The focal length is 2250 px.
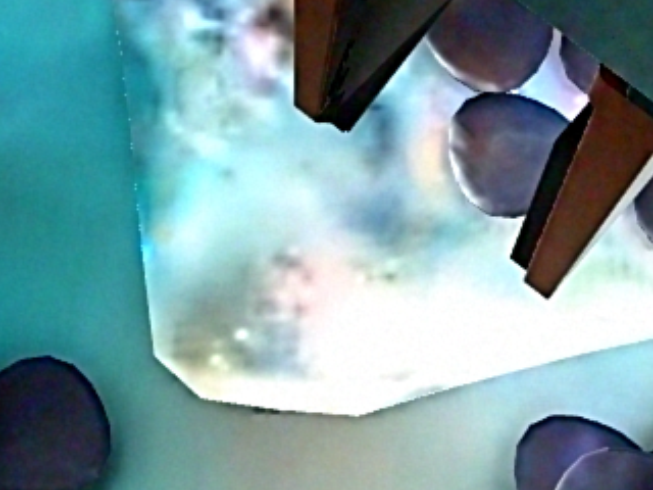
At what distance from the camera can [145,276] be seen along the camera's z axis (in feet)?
1.033

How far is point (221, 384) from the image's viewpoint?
30.9cm

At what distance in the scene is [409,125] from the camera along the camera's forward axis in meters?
0.326

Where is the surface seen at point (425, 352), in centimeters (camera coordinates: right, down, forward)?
(1.4, 1.5, 31.2)

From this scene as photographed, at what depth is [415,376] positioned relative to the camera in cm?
31.1

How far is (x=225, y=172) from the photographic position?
32.1 centimetres

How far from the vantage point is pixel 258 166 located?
1.055 feet

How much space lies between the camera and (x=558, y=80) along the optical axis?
0.330 meters

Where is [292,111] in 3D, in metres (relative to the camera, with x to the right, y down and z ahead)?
(-0.005, -0.019, 0.325)

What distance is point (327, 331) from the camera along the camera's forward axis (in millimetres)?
312

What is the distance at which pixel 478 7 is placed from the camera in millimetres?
331
